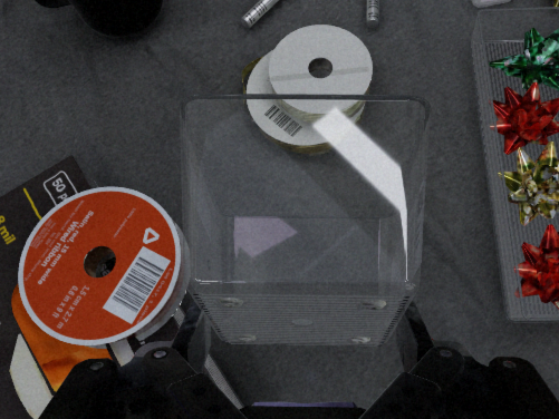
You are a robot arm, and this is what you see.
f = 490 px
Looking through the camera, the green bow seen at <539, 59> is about 41.5 cm away.
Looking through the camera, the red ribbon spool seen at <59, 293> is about 29.3 cm away.
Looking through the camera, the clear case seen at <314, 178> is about 17.5 cm away.
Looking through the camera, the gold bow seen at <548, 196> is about 36.1 cm away.
